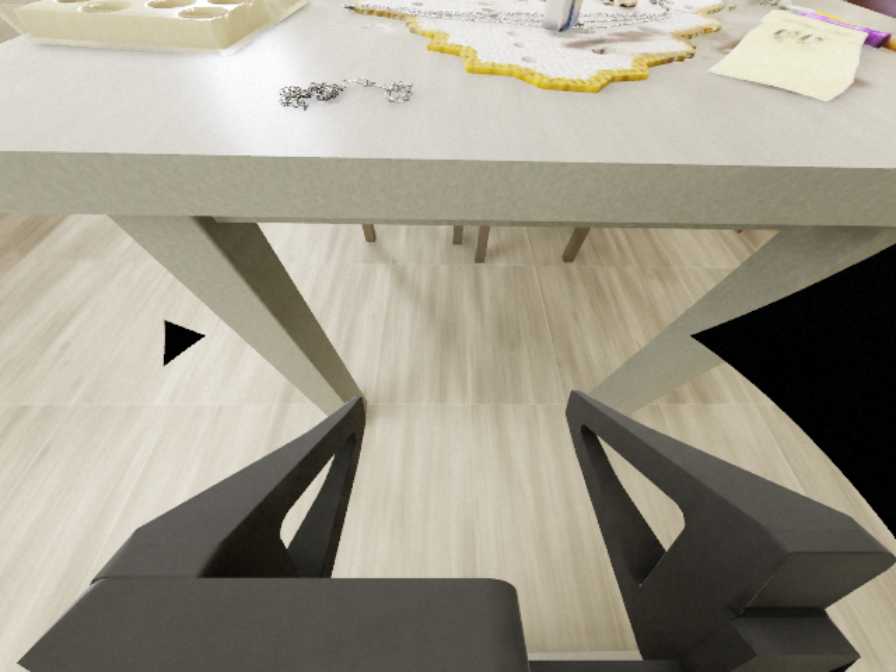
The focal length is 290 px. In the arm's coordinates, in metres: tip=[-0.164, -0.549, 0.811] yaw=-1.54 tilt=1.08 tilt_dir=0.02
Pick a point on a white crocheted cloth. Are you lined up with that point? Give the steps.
White crocheted cloth: at (613, 48)
Spot straight below the gripper: (444, 500)
Error right in the image ≈ 0.145 m
Error up in the image ≈ 0.329 m
Image right, in the arm's axes = (cos(yaw), sin(yaw)) = (cos(-1.54), sin(-1.54)) = (0.031, -1.000)
Image up, in the arm's axes = (-sin(yaw), cos(yaw)) = (1.000, 0.031)
Move = error right · image right + error up · image up = 0.145 · (0.031, -1.000) + 0.329 · (1.000, 0.031) = (0.333, -0.135) m
New position = tip + move = (-0.164, -0.549) + (0.333, -0.135) = (0.169, -0.684) m
Length of the move = √(0.333² + (-0.135)²) = 0.359 m
Lined up (within 0.02 m)? 0.359 ≥ 0.02, so no
